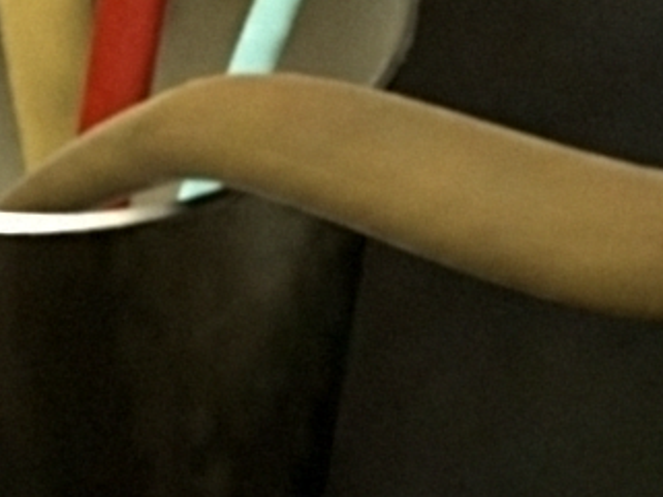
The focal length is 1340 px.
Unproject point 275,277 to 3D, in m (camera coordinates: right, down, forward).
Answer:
(-0.010, 0.005, 0.243)

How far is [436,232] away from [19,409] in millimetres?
116

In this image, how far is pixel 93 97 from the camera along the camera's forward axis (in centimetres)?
29.3

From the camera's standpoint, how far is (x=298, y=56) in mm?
322

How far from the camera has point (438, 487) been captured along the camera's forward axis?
0.366m

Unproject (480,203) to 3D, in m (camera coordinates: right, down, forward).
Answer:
(0.017, -0.005, 0.155)

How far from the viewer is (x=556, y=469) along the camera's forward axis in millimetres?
374

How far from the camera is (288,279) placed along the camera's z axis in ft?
0.811

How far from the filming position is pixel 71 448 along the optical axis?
0.256 meters

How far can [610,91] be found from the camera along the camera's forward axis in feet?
1.577

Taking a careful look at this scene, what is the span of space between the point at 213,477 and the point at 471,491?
0.354 feet

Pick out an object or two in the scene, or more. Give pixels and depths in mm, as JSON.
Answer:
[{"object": "wooden utensil", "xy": [273, 139], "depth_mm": 182}]

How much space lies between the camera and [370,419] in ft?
1.244

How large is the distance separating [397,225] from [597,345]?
0.253 m
